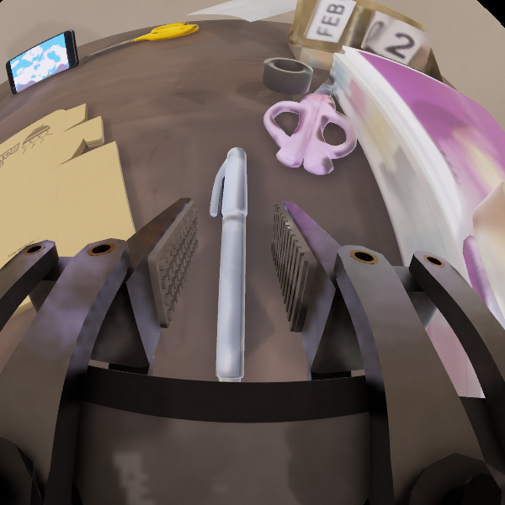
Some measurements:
The day blocks at pixel <383, 30>: still ahead of the fingertips after they advance 10 in in the direction they face? Answer: no
How far across, left or right, is the month block at pixel <321, 21> from the jaws? Report lengths in inches. Number only. Use signs: + is left. Answer: -3.8
whats the distance to the pink scissors at pixel <310, 108> from the gripper fingers
Report lengths in inches. Number only. Answer: 5.5
Distance from the end of the fingers to the small grey tape roll at pixel <280, 70>, please. Report lengths in inches. Number only. Answer: 5.9
